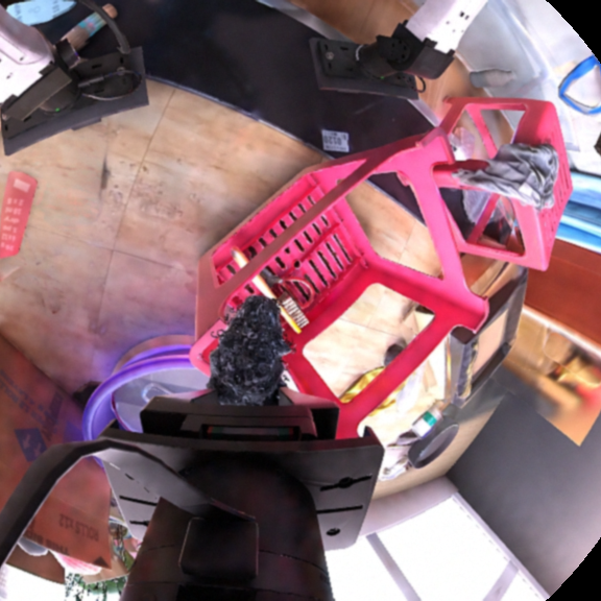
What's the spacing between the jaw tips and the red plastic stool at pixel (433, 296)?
about 0.413 m
